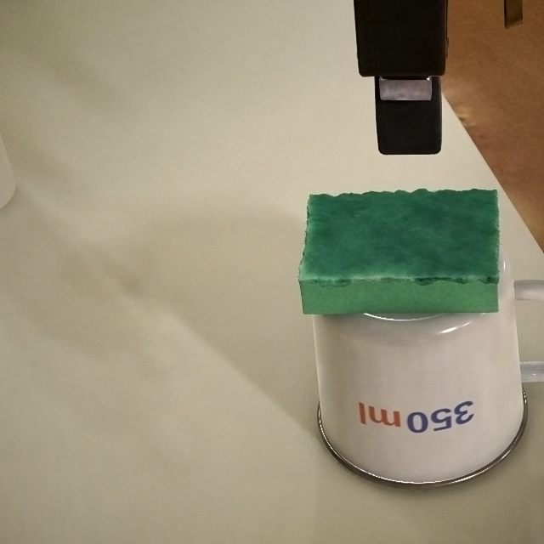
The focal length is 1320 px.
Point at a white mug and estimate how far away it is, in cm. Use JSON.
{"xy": [443, 407], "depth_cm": 55.5}
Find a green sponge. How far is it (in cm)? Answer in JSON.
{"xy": [370, 247], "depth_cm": 54.6}
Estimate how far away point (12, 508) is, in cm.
60.6
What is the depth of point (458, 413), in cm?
55.9
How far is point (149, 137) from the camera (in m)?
0.836
